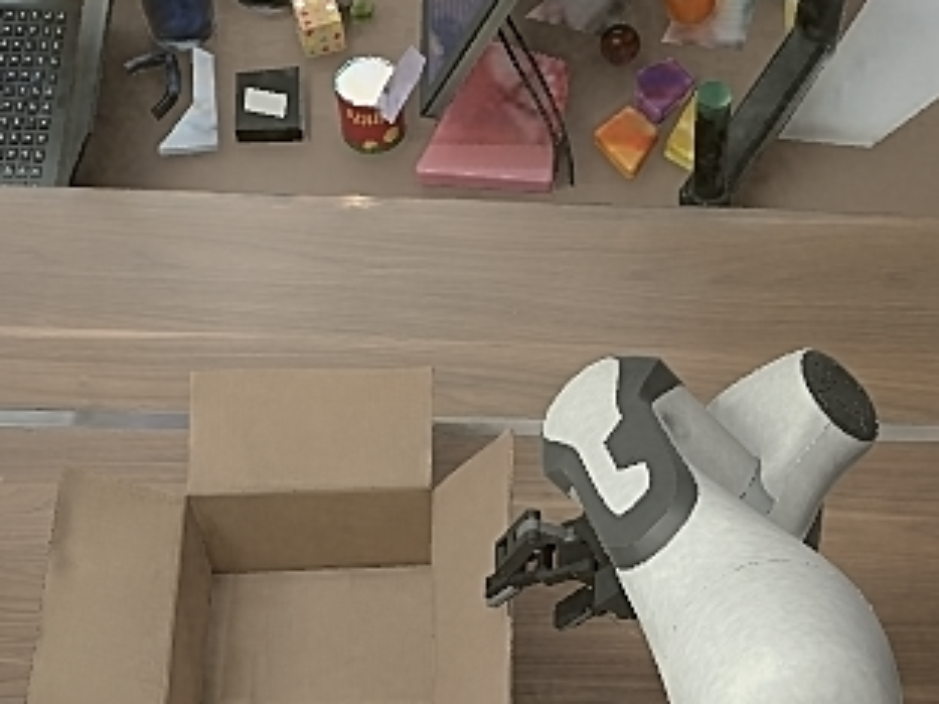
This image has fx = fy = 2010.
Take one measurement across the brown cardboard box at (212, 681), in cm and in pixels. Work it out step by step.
Physical size ≈ 36.0 cm
Endpoints: (30, 681), (509, 681)
Apparent size = 509 − 30 = 479 px
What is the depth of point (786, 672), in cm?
88.2
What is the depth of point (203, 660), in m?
1.70
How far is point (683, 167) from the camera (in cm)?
214.2
